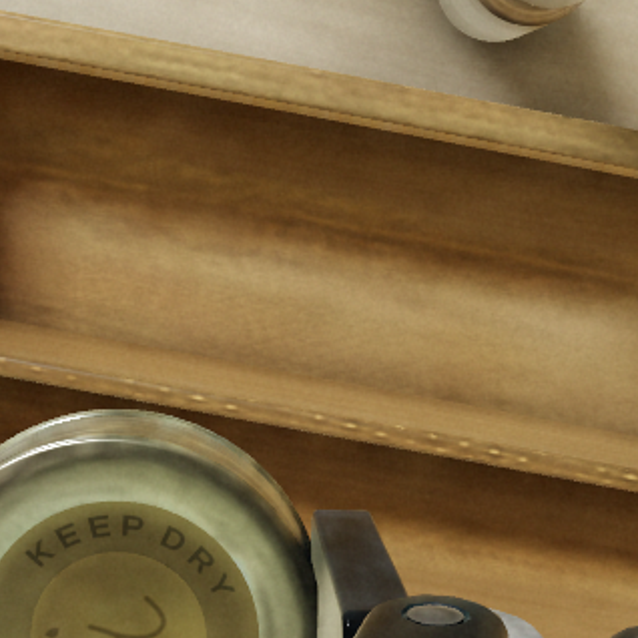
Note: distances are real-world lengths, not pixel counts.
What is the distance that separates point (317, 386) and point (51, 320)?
0.210ft

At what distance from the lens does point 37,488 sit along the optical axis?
127 millimetres

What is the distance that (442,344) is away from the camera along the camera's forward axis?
0.923 ft

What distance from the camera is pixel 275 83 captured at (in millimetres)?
228

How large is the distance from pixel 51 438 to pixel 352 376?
0.157m

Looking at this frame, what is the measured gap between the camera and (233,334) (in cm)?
27.8

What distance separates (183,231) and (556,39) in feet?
0.316

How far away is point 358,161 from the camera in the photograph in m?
0.274

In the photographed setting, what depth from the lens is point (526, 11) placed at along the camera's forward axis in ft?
0.791

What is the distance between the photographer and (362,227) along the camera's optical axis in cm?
27.6

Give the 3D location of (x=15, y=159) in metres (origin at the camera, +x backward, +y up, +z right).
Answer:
(-0.269, 0.036, -0.069)

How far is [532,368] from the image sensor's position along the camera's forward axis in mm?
284

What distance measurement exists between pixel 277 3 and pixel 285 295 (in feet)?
0.219

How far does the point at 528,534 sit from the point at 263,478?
6.45 inches

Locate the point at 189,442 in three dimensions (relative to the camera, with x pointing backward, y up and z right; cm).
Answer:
(-13.2, -1.4, -1.4)

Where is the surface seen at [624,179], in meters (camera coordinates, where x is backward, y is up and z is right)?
(-0.279, 0.031, 0.069)

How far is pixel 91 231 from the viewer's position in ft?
0.894

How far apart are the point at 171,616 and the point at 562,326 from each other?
0.171 m
